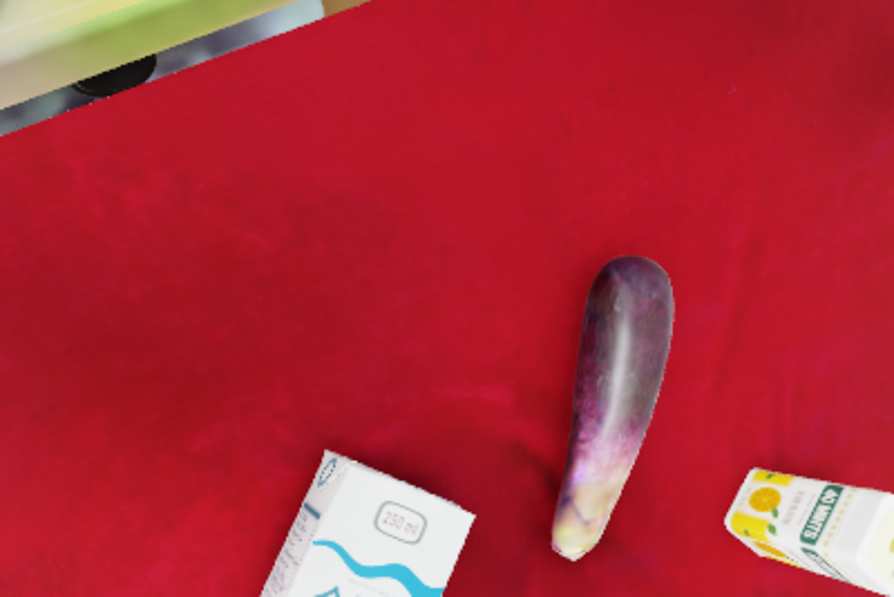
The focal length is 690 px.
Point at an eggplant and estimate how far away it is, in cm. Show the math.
Position in the image: (622, 392)
Opposite edges: (590, 547), (639, 255)
Apparent span = sqrt((639 - 590)^2 + (547 - 255)^2) = 296 px
True span: about 14.8 cm
Distance from the camera = focal length * true span / apparent span = 690 * 14.8 / 296 = 34.5 cm
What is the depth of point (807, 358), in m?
0.429
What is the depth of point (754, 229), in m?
0.412
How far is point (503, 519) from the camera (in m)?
0.360
